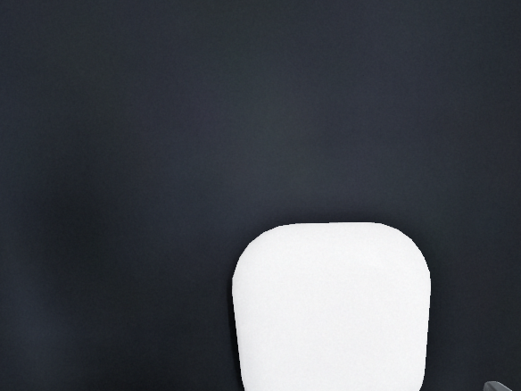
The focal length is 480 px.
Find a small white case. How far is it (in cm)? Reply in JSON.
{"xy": [323, 361], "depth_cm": 12.4}
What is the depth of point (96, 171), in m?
0.123
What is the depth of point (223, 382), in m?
0.151
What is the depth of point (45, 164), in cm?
12.2
